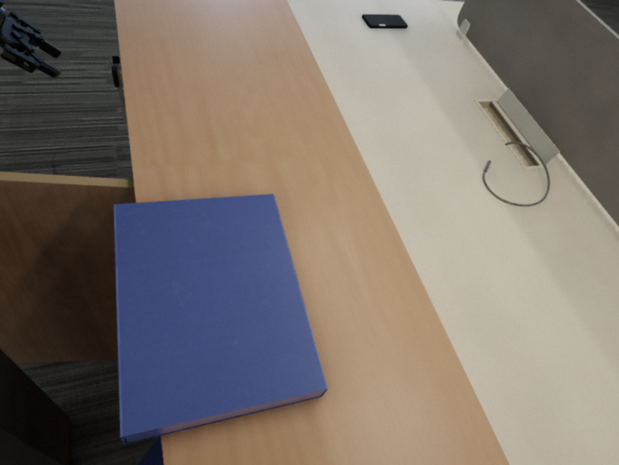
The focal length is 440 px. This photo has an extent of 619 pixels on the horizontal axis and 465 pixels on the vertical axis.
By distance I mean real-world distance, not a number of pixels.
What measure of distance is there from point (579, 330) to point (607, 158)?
0.477m

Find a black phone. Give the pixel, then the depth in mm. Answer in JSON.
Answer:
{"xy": [386, 23], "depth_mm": 1460}

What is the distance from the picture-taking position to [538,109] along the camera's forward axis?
4.128 feet

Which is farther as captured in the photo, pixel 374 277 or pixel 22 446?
pixel 22 446

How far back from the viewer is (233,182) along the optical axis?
2.452 feet

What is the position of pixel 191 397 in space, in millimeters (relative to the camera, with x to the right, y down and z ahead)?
(-135, 188, 500)

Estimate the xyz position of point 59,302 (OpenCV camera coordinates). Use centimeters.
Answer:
(-57.5, 16.1, 101.8)

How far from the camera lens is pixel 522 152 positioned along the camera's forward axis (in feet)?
4.099

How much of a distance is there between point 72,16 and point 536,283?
2596 mm

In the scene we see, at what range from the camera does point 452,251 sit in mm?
947

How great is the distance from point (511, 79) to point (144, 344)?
1306 millimetres

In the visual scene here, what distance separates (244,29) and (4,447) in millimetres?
1029

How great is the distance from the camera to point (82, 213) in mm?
768

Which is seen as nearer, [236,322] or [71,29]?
[236,322]

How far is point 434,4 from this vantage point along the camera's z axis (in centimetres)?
163.9

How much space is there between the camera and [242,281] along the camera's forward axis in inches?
23.60

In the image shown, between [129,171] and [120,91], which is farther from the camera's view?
[129,171]

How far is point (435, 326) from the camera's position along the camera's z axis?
66.0 centimetres

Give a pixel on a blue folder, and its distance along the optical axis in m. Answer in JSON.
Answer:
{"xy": [244, 345], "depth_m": 0.548}
